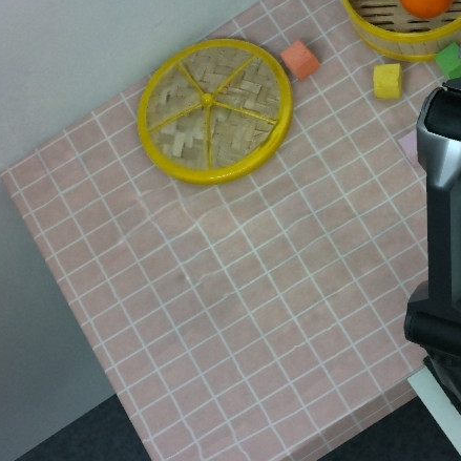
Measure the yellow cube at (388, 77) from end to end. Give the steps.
Real span ~ 4.7 cm
Edges: (388, 64), (388, 98)
Apparent span = 98 - 64 = 34 px
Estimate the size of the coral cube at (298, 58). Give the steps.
Real span ~ 5.0 cm
Edges: (288, 47), (311, 74)
Apparent span = sqrt((311 - 288)**2 + (74 - 47)**2) = 35 px
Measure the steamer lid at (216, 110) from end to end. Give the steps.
Real span ~ 21.9 cm
Edges: (144, 147), (286, 76)
Apparent span = sqrt((286 - 144)**2 + (147 - 76)**2) = 159 px
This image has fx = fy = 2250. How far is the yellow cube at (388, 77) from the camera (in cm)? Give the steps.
Depth = focal length * real span / apparent span = 2250 * 4.7 / 34 = 311.0 cm
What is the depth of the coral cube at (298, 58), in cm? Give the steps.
Depth = focal length * real span / apparent span = 2250 * 5.0 / 35 = 321.4 cm
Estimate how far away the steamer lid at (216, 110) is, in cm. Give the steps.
Depth = focal length * real span / apparent span = 2250 * 21.9 / 159 = 309.9 cm
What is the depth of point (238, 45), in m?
3.129
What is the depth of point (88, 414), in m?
3.806
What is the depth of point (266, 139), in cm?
305.4
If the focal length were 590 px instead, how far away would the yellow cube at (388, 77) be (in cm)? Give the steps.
Depth = focal length * real span / apparent span = 590 * 4.7 / 34 = 81.6 cm
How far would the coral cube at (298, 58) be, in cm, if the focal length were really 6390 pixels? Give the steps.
Depth = focal length * real span / apparent span = 6390 * 5.0 / 35 = 912.9 cm
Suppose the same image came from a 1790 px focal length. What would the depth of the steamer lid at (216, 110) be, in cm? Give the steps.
Depth = focal length * real span / apparent span = 1790 * 21.9 / 159 = 246.5 cm
